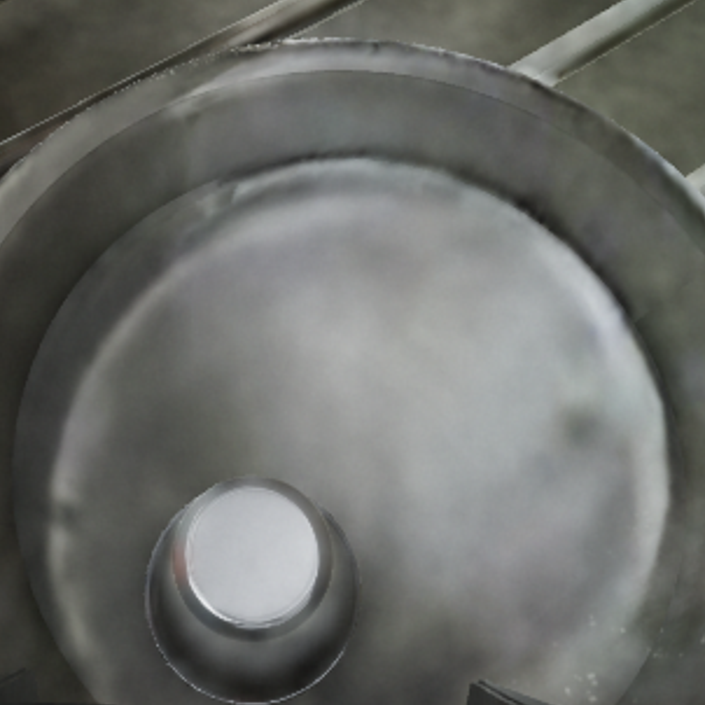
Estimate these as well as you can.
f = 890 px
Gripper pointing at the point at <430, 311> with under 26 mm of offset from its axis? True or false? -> False
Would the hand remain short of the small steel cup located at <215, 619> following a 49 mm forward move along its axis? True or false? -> False
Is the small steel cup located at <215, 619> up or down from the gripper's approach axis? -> Down
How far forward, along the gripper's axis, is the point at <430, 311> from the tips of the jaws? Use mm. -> ~162 mm
